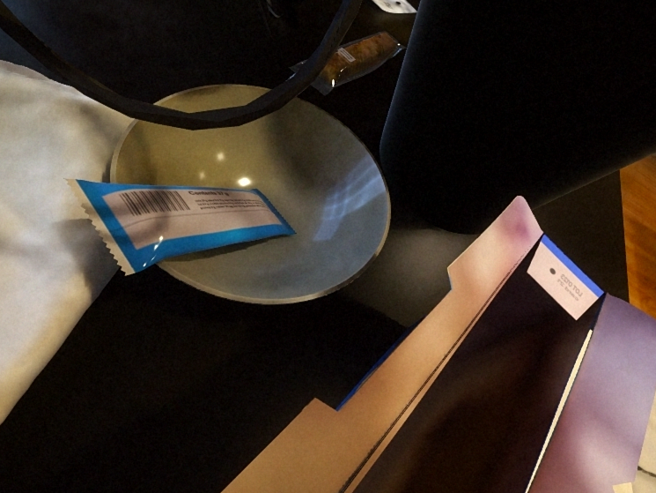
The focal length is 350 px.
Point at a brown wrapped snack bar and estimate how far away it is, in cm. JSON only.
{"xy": [346, 68], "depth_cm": 36.9}
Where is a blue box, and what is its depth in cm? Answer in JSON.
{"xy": [405, 450], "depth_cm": 19.1}
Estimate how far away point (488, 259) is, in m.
0.132
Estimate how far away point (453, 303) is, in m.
0.117
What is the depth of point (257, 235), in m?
0.228
